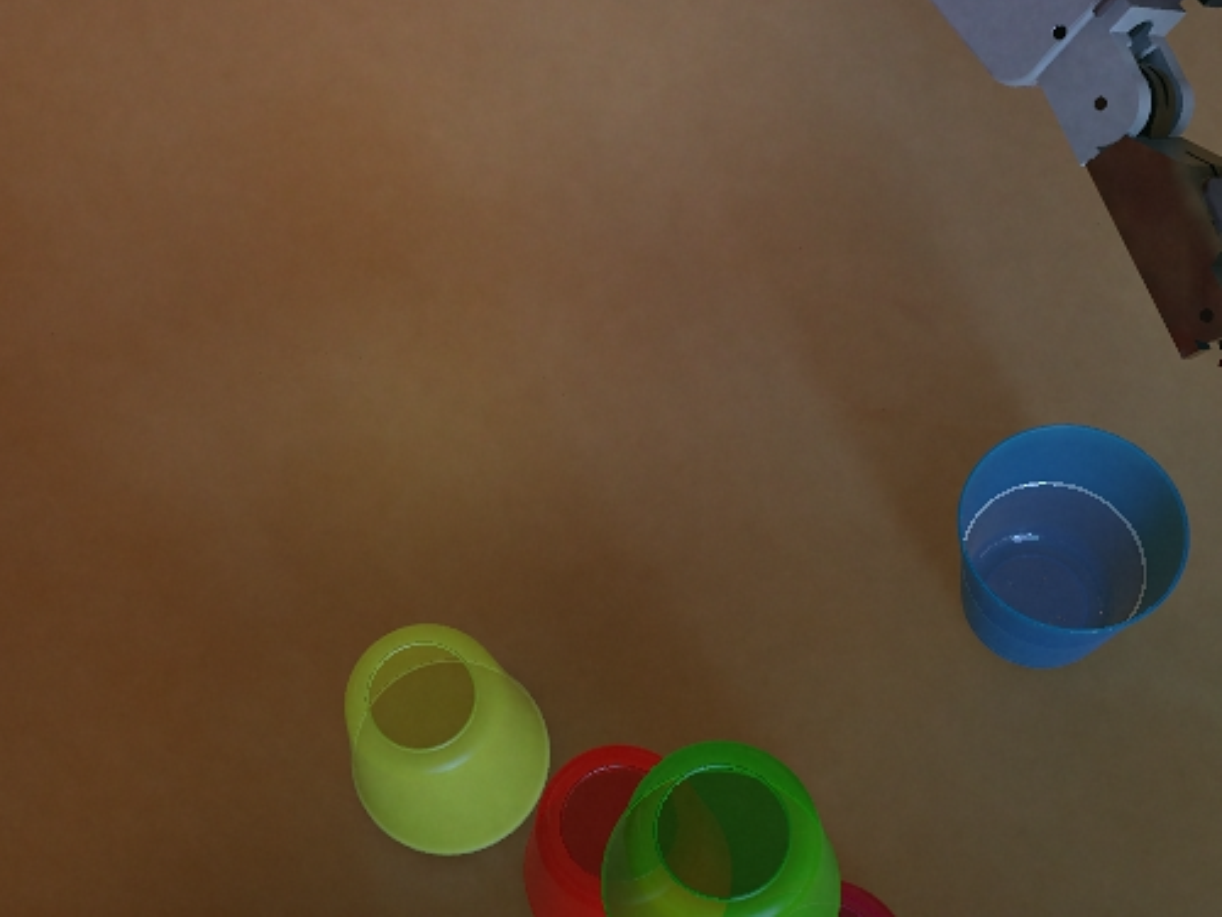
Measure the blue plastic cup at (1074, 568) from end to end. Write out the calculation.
Physical size ≈ 8.8 cm
Edges: (1074, 426), (1074, 662)
Size in pixels = 662 − 426 = 236 px
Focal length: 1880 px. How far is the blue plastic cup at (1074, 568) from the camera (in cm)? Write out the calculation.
Depth = focal length × physical size ÷ size in pixels = 1880 × 8.8 ÷ 236 = 70.1 cm
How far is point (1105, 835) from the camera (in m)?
0.70
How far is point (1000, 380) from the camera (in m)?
0.77
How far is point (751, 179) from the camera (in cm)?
82.7
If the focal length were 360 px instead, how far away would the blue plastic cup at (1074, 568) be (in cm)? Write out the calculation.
Depth = focal length × physical size ÷ size in pixels = 360 × 8.8 ÷ 236 = 13.4 cm
